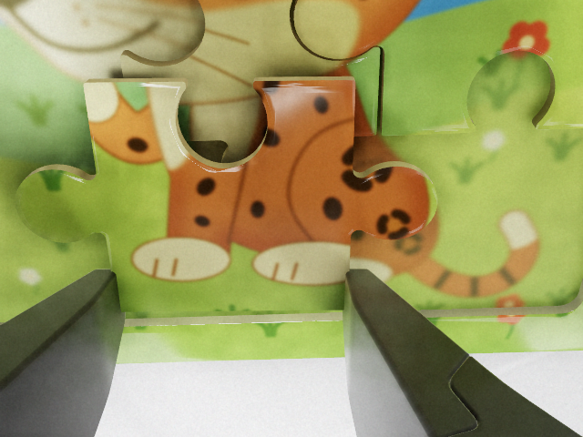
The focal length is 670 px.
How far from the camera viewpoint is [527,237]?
4.90 inches

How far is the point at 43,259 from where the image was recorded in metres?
0.127

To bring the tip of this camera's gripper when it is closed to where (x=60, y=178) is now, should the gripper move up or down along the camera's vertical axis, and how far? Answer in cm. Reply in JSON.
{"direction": "up", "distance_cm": 2.0}

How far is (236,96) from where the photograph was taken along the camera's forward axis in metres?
0.106

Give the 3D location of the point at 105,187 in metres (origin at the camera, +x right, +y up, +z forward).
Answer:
(-0.029, 0.005, 0.105)

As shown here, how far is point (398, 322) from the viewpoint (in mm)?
92

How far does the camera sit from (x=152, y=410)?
155 mm

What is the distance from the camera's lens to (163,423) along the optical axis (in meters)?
0.158

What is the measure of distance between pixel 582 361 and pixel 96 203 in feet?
0.357

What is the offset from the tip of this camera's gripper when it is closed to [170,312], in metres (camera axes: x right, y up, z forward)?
(-0.014, -0.005, 0.017)

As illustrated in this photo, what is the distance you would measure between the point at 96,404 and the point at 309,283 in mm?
39

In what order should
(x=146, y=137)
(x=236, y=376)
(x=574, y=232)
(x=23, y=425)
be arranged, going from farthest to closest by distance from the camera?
(x=236, y=376) > (x=574, y=232) > (x=146, y=137) > (x=23, y=425)

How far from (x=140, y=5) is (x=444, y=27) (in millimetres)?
46

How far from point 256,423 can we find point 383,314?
0.248 feet

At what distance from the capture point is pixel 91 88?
98 millimetres

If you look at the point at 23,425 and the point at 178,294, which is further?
the point at 178,294

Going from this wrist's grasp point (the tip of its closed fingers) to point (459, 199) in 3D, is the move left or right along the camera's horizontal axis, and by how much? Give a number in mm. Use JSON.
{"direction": "right", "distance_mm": 41}

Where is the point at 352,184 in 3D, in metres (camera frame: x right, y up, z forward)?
(0.010, 0.005, 0.105)

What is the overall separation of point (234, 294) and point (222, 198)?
0.018m

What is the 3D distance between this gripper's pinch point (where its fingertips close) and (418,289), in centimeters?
3.8

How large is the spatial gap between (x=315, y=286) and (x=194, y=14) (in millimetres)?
48

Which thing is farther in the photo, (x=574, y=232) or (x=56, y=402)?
(x=574, y=232)

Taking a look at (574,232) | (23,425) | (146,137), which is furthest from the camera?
(574,232)

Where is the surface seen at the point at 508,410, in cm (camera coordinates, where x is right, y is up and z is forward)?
(2.3, -2.0, 7.0)

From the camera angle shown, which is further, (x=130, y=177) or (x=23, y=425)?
(x=130, y=177)

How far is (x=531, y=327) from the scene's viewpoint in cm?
13.4

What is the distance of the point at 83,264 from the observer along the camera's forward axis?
128mm
